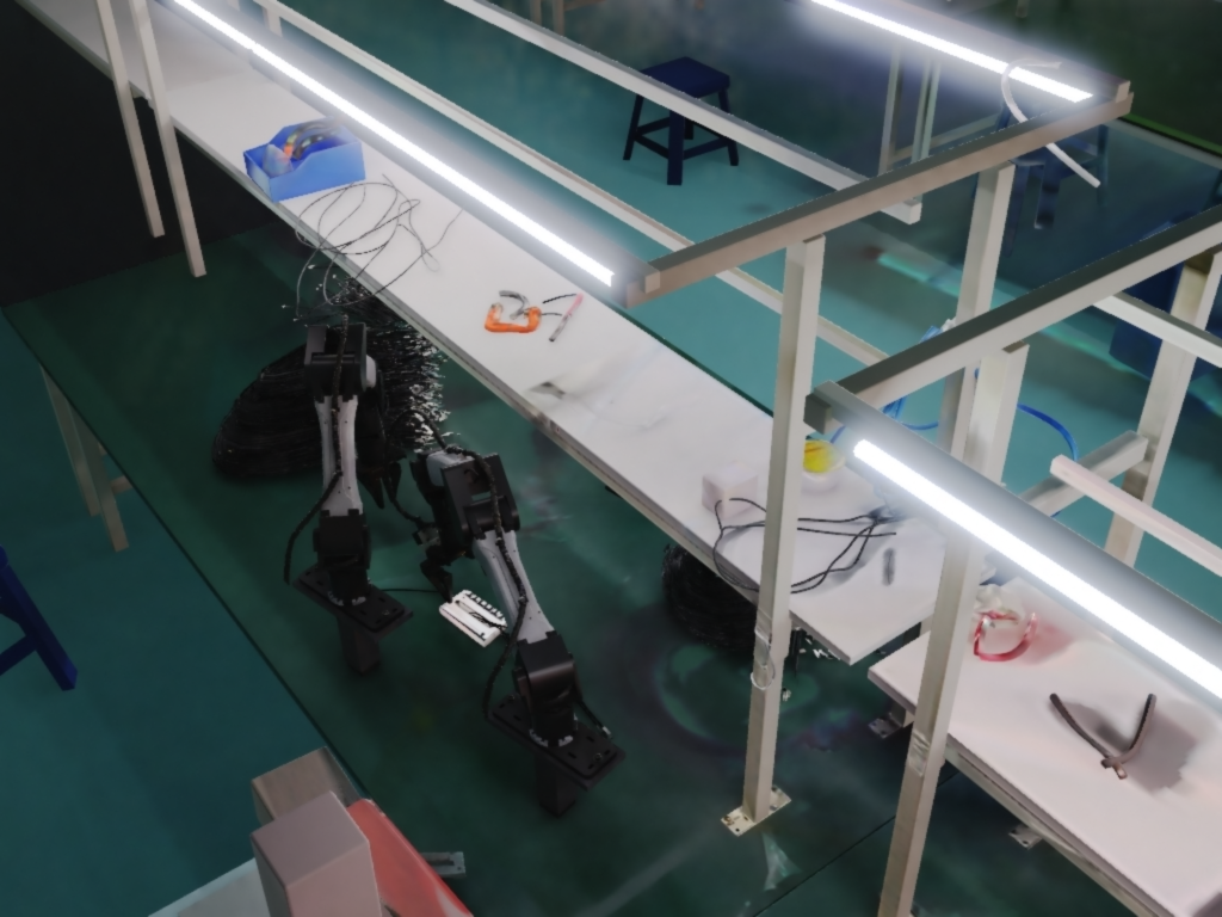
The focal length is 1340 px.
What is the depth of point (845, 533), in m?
1.886
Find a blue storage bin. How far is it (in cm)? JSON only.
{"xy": [339, 149], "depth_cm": 282.1}
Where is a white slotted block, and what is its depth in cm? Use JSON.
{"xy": [460, 611], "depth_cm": 240.8}
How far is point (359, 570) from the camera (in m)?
2.181
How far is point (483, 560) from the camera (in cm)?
200.5
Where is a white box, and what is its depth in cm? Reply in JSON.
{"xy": [722, 484], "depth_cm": 193.5}
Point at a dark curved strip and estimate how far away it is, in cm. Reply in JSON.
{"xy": [1137, 742], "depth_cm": 159.8}
